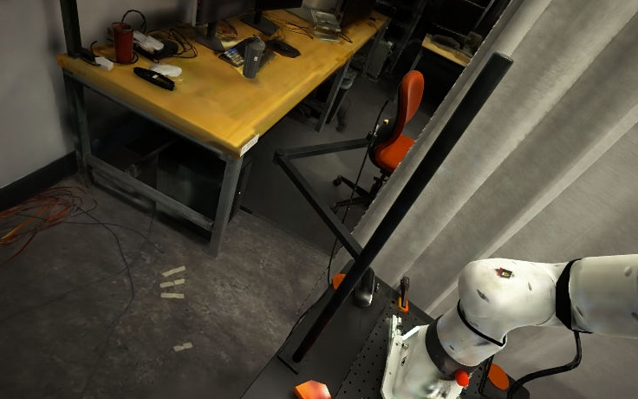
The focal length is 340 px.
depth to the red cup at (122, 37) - 1.46 metres
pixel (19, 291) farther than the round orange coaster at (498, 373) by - 0.49 metres
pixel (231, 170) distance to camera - 1.46 metres
